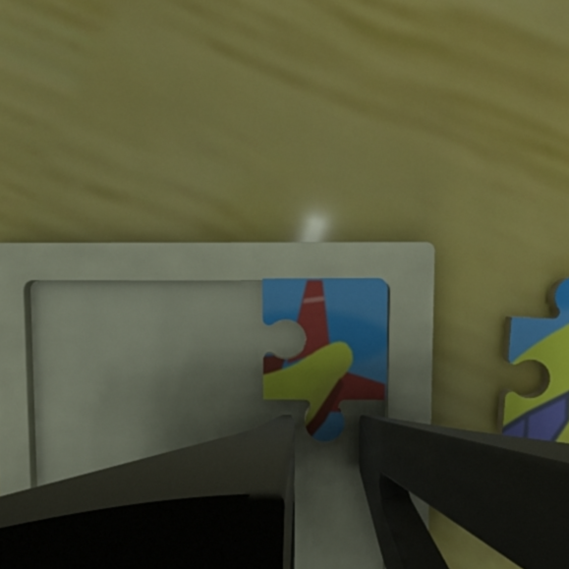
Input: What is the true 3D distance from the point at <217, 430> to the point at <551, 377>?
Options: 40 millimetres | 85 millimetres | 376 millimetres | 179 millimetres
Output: 85 millimetres
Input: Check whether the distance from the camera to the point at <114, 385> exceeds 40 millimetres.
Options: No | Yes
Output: Yes
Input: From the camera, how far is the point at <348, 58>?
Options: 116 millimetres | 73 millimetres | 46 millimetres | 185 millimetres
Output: 73 millimetres
